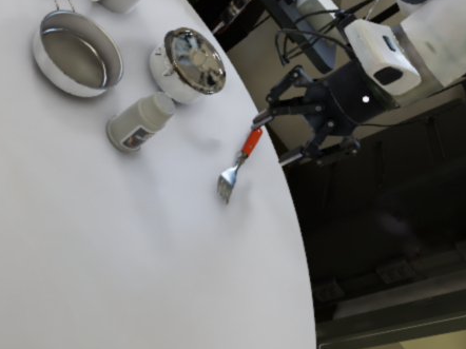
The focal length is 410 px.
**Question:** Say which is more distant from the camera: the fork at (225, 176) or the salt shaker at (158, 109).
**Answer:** The fork.

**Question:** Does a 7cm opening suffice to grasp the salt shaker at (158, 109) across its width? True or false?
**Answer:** true

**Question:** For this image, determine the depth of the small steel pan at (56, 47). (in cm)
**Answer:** Approximately 44.2cm.

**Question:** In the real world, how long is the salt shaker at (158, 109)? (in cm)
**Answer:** Looks like 7.9cm.

